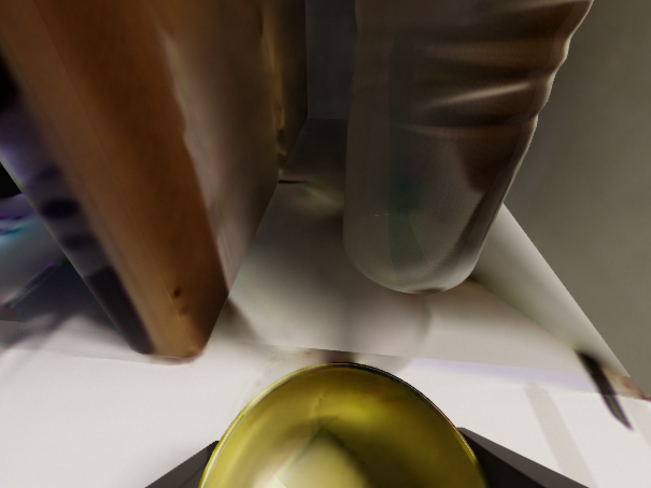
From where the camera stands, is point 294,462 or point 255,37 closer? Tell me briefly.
Point 294,462, by the look of it.

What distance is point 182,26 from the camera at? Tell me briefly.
96 mm.

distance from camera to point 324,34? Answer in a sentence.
Point 324,34 sits about 346 mm away.

